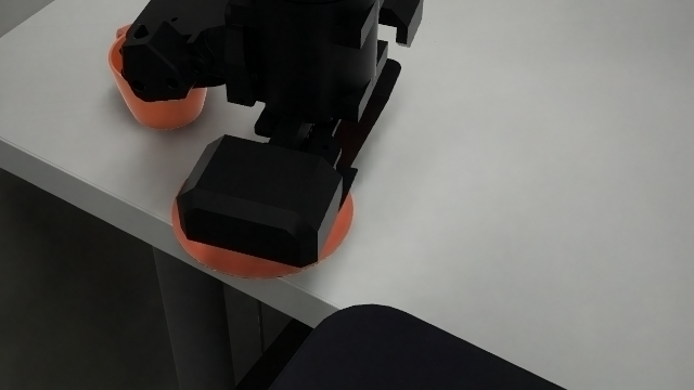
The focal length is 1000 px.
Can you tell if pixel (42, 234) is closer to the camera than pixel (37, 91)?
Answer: no
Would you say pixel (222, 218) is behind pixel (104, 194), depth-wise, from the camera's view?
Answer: no
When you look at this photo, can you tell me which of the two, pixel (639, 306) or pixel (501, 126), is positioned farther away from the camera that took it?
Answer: pixel (501, 126)
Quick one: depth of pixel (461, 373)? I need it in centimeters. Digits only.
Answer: 33.7
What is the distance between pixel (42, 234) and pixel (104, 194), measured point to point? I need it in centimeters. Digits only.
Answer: 24.6
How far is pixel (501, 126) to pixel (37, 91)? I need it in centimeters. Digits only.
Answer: 28.3
